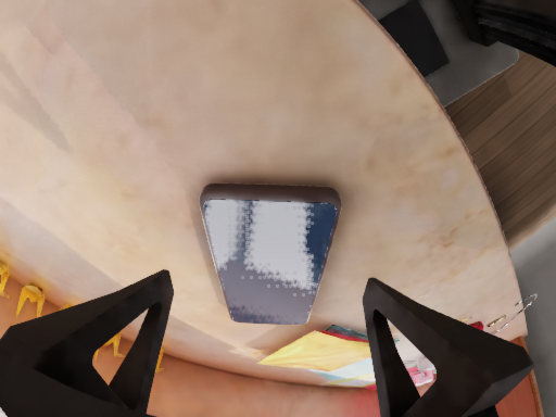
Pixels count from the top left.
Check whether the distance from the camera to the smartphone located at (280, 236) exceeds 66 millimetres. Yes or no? yes
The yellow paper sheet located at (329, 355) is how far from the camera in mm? ~323 millimetres
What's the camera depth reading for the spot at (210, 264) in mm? ~196 millimetres
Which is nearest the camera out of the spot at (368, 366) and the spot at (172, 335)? the spot at (172, 335)
